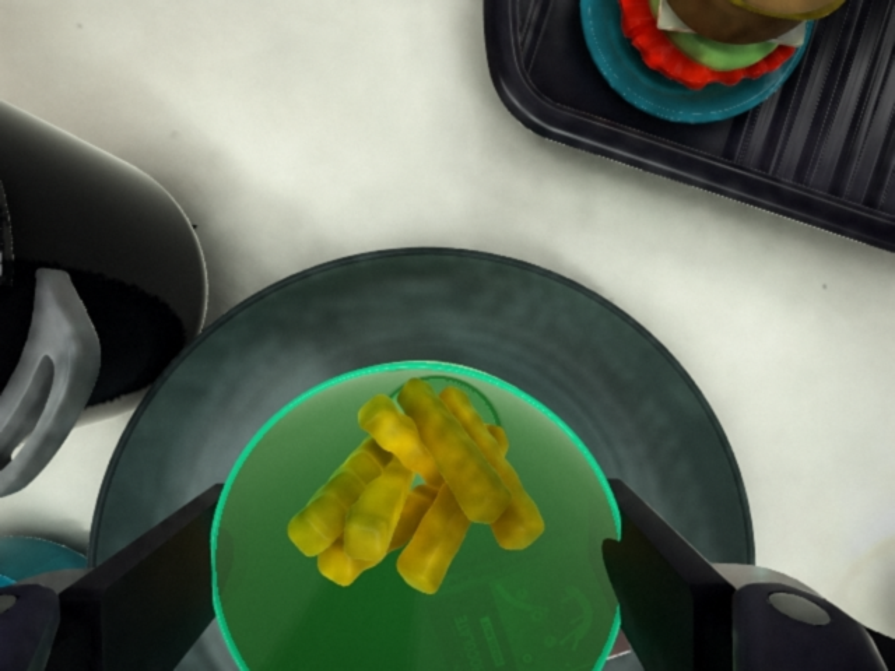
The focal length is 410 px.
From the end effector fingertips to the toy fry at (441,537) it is two centimetres.
